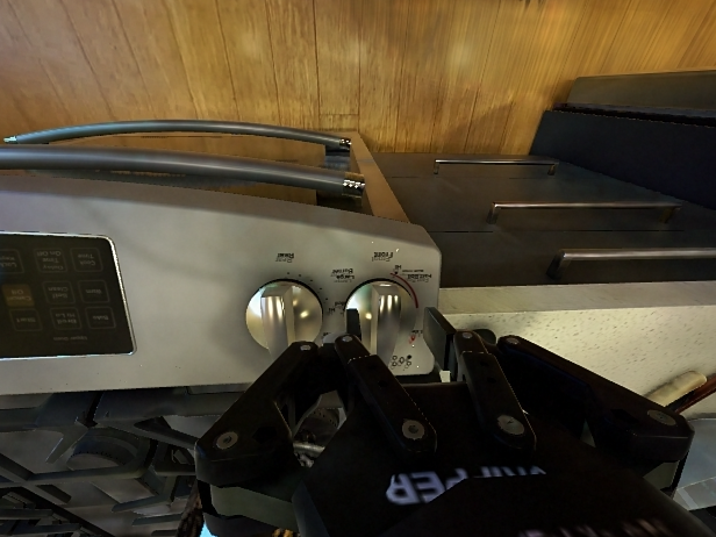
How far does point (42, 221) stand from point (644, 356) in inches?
21.28

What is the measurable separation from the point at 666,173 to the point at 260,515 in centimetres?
95.3

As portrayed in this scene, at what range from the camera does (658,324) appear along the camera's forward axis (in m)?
0.257

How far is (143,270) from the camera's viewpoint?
18.3 centimetres

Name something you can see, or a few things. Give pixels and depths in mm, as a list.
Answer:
- drawer [599,198]: 573 mm
- range knob [301,312]: 180 mm
- black stove grate [69,413]: 204 mm

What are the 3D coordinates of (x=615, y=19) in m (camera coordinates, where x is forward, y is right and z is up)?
(0.833, 0.810, 0.786)

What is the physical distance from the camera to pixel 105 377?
0.198 meters

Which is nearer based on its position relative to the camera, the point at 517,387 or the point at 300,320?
the point at 517,387

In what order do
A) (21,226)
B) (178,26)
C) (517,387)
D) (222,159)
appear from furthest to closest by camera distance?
(178,26)
(222,159)
(21,226)
(517,387)

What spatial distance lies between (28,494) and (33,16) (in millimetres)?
1167

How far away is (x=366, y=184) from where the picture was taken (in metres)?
0.396

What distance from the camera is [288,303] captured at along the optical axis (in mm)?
169

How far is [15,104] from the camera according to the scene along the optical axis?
833 mm

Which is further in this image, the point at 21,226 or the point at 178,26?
the point at 178,26

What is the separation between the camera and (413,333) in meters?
0.209

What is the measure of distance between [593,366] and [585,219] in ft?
1.004

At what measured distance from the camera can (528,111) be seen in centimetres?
96.2

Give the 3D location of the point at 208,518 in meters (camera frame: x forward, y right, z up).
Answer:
(0.070, -0.039, -0.066)
